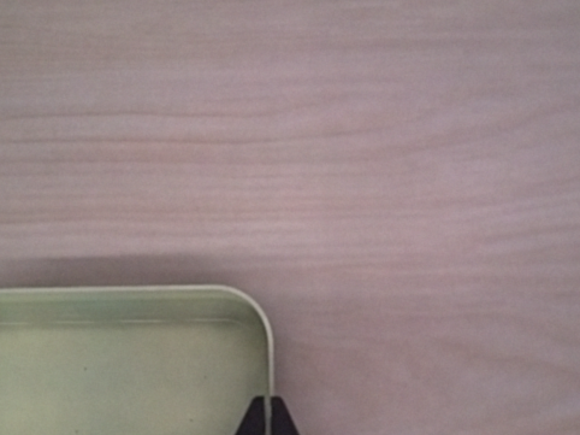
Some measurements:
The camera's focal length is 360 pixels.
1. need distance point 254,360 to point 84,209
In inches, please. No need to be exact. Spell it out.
Four inches
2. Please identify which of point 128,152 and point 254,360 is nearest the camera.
Point 254,360
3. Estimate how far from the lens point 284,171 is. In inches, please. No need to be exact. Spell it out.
Seven inches
